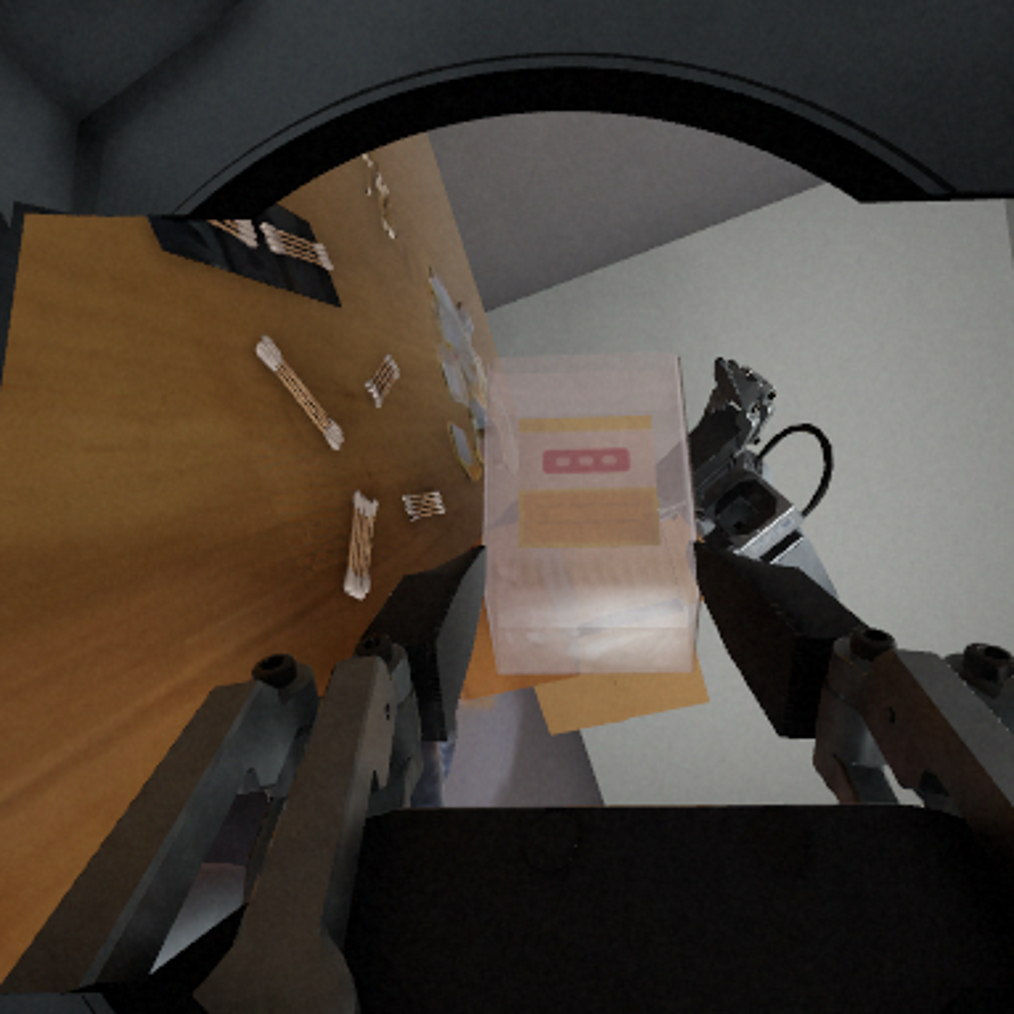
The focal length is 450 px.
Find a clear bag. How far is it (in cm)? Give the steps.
Position in the image: (559, 578)
Edges: (584, 355), (595, 674)
Apparent size = sqrt((595 - 584)**2 + (674 - 355)**2) = 319 px
True size ~ 9.3 cm
Depth = focal length * true size / apparent size = 450 * 9.3 / 319 = 13.1 cm
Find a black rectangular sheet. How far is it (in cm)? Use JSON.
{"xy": [207, 236], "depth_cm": 22.5}
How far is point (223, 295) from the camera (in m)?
0.23
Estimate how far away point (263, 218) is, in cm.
27.5
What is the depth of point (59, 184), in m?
0.01
